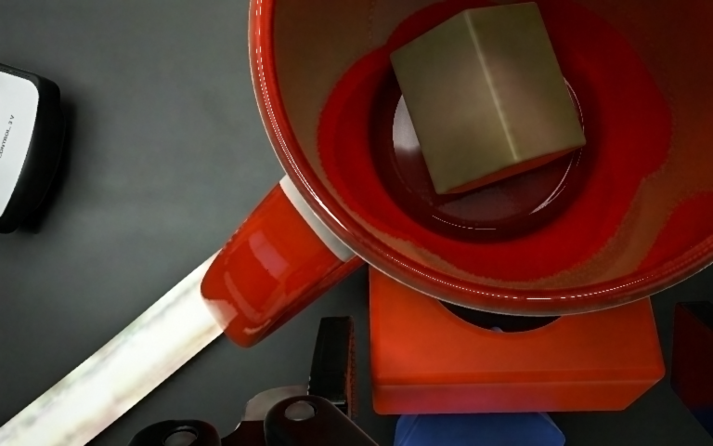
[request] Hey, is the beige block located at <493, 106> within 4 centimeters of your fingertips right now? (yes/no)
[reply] no
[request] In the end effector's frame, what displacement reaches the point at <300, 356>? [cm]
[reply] left by 5, then down by 3, then forward by 5
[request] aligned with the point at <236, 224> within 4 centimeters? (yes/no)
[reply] no
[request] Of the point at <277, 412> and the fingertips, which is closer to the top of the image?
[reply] the fingertips
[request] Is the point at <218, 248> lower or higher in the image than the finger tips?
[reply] higher
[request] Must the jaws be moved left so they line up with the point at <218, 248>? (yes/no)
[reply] yes
